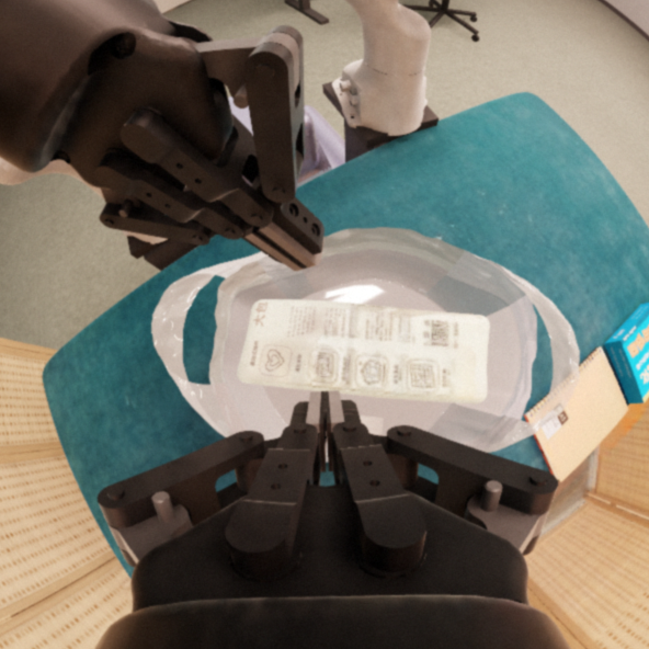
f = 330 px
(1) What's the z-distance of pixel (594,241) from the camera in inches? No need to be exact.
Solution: 20
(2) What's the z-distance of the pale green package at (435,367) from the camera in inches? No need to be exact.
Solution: 13
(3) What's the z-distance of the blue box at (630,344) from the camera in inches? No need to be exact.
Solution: 17
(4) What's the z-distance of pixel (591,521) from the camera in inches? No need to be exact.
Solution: 34
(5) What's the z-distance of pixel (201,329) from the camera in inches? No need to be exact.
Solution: 21
